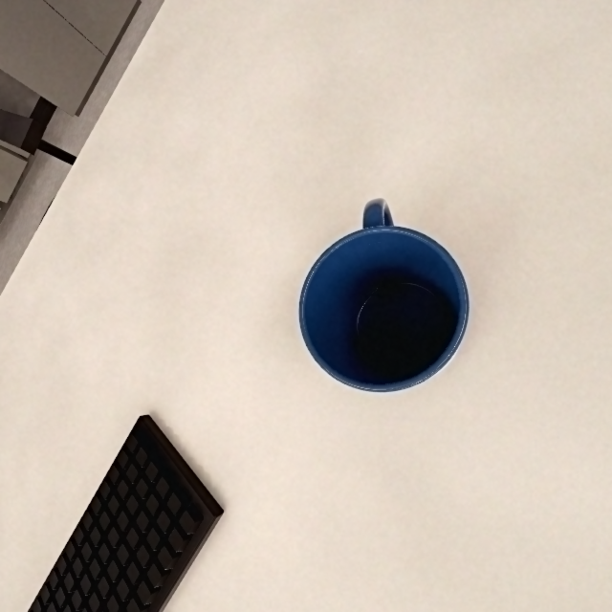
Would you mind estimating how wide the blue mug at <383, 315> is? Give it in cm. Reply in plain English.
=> The width of the blue mug at <383, 315> is 8.0 centimeters.
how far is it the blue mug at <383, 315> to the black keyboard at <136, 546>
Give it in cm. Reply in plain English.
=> From the blue mug at <383, 315> to the black keyboard at <136, 546> it is 30.3 centimeters.
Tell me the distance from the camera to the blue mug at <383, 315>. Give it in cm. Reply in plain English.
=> The picture puts the blue mug at <383, 315> at a depth of 22.8 centimeters.
